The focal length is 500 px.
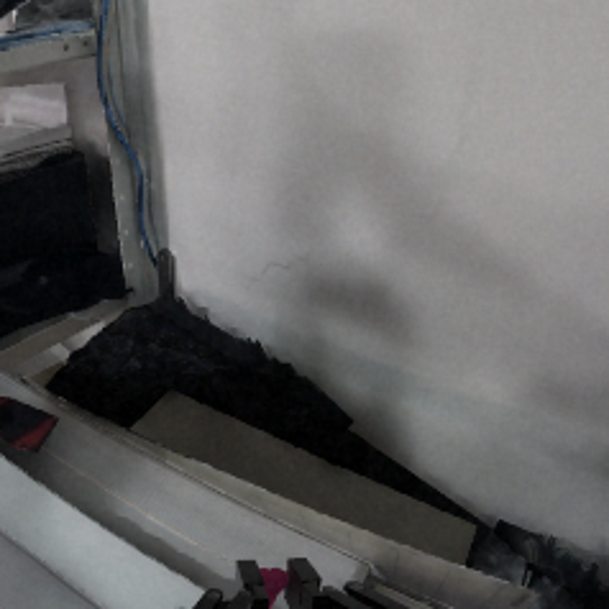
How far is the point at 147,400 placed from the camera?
0.510 m

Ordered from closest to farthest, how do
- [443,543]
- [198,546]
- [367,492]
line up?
[198,546] < [443,543] < [367,492]

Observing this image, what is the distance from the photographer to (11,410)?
10.70 inches

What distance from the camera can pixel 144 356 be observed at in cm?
56.0

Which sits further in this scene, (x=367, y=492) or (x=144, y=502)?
(x=367, y=492)

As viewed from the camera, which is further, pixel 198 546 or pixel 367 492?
pixel 367 492

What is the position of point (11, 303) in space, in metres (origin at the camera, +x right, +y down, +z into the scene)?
(-0.356, -0.006, 0.541)

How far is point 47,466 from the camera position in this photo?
0.256m

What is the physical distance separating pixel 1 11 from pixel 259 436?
518 mm

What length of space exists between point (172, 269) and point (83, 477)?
16.90 inches

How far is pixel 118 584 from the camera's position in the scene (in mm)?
197

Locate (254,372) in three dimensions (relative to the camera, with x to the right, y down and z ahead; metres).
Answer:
(-0.056, 0.077, 0.565)

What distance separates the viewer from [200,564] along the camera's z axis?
0.726 ft

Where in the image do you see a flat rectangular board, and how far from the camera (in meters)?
(190,446), 0.468 meters

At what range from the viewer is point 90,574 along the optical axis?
0.656ft

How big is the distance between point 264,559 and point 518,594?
128 mm

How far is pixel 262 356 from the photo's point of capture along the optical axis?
56.5cm

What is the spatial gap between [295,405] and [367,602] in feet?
1.259
